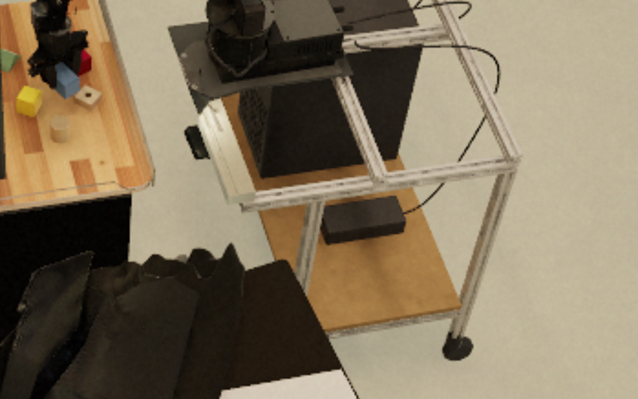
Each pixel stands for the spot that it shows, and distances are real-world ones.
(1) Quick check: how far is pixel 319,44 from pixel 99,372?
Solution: 62 centimetres
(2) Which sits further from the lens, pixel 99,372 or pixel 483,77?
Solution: pixel 483,77
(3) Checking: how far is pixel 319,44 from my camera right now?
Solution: 248 centimetres
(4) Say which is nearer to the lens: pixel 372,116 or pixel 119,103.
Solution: pixel 119,103
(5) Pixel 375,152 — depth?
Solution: 245 centimetres
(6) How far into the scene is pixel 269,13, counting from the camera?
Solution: 244 centimetres
